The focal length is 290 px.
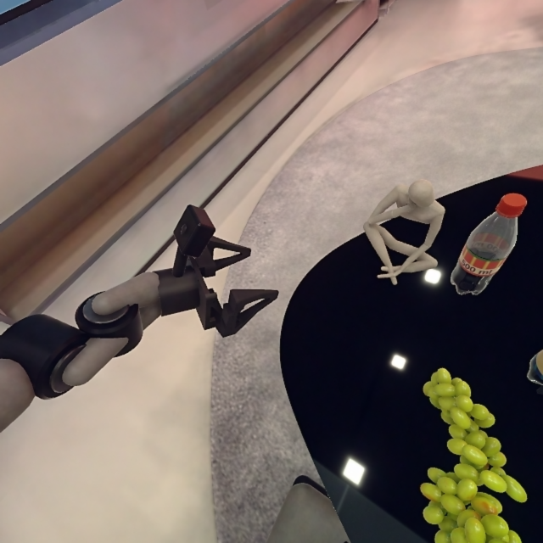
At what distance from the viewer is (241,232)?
140.1 cm

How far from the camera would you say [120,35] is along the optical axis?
990 millimetres

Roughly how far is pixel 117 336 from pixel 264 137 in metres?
1.748

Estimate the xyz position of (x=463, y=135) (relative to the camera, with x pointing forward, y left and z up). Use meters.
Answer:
(1.413, -0.944, 0.669)

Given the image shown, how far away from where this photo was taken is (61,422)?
105.2 centimetres

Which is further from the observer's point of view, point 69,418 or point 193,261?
point 69,418

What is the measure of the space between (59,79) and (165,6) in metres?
0.502

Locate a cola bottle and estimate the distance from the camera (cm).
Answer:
(481, 256), 48.1 cm

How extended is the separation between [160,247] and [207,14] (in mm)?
1027

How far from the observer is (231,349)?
1054 mm

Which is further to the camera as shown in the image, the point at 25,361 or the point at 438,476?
the point at 438,476

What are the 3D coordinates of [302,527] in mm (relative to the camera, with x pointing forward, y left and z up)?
(585, -63, -521)

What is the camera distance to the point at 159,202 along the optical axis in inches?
52.60

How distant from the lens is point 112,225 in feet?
4.162

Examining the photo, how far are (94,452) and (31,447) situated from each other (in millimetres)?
270

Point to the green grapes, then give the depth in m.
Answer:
[459,413], 0.416 m

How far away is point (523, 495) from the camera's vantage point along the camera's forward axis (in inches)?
14.49

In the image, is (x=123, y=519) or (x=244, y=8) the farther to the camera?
(x=244, y=8)

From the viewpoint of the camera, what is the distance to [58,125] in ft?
3.063
